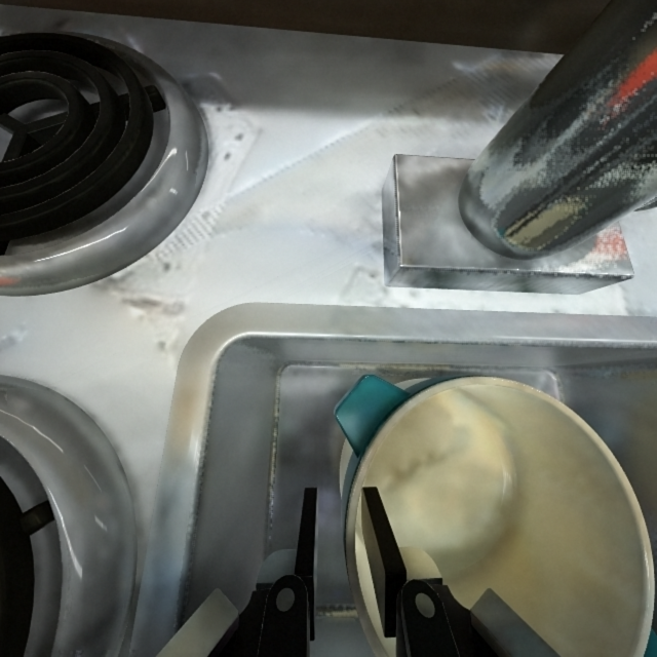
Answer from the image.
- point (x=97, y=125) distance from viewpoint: 8.2 cm
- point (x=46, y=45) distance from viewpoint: 9.1 cm
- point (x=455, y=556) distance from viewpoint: 13.0 cm
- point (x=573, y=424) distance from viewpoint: 9.5 cm
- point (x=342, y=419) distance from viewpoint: 9.3 cm
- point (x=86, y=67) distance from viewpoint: 8.8 cm
